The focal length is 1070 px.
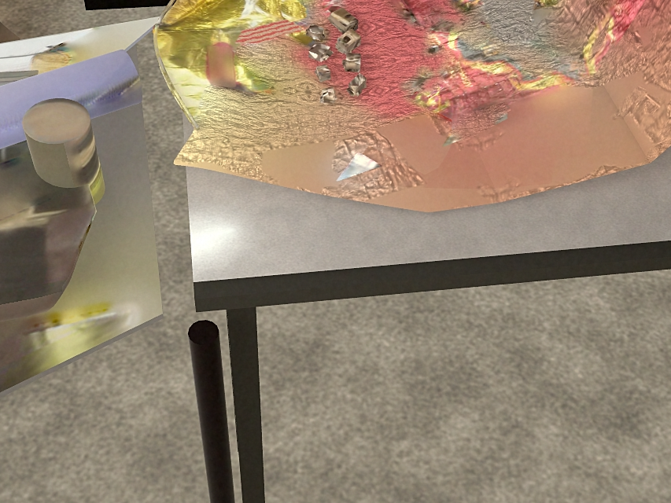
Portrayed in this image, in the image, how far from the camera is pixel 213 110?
1.514 m

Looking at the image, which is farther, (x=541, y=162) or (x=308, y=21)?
(x=308, y=21)

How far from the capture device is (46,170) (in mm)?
1430

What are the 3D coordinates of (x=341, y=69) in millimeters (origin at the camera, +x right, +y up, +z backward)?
(10, 279, -1635)

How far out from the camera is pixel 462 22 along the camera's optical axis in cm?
170.2

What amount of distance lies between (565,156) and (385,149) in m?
0.255

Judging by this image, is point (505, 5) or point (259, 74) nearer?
point (259, 74)

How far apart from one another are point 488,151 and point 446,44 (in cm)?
23.9

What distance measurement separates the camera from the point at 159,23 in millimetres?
1596

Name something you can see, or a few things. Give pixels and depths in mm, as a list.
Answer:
- grey-brown container (64, 161): 1414 mm

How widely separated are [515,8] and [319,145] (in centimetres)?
43.7

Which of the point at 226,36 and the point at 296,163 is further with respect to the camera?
the point at 226,36

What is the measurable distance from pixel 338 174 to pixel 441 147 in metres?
0.163

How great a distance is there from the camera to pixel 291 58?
5.359 ft

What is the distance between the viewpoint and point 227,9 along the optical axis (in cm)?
167.1

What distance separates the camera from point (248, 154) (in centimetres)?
147.5

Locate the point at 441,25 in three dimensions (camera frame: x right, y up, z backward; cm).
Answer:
(17.0, 36.2, -170.3)

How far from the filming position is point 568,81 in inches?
62.63
